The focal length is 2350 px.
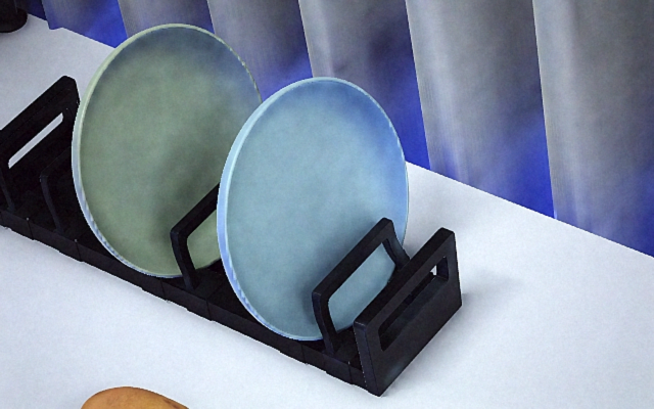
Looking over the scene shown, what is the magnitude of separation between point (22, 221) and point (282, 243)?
0.270m

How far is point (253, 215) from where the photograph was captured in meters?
1.717

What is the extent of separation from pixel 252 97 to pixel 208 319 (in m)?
0.182

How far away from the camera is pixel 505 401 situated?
5.645 feet

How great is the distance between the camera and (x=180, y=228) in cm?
179.1

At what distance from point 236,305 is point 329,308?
75 mm

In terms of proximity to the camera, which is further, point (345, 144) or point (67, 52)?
point (67, 52)

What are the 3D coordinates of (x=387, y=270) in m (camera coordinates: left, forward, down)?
(-0.046, 1.795, 0.050)

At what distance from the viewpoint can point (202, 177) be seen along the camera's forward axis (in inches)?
73.09

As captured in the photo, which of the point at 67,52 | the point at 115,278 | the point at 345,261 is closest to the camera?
the point at 345,261

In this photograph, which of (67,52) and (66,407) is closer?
(66,407)

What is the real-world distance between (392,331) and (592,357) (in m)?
0.149

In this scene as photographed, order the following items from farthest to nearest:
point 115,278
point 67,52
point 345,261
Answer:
point 67,52
point 115,278
point 345,261

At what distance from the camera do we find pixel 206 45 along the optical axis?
1834 mm

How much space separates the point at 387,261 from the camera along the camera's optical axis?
70.83 inches

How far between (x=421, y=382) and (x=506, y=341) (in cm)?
7.4

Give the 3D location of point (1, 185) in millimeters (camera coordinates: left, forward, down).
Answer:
(263, 1903, -15)

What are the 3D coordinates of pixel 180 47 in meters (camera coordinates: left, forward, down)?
(0.114, 1.824, -0.122)

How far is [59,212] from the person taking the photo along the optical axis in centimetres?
187.8

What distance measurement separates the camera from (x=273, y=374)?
5.813ft

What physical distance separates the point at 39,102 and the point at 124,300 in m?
0.189

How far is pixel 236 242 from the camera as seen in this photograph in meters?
1.704
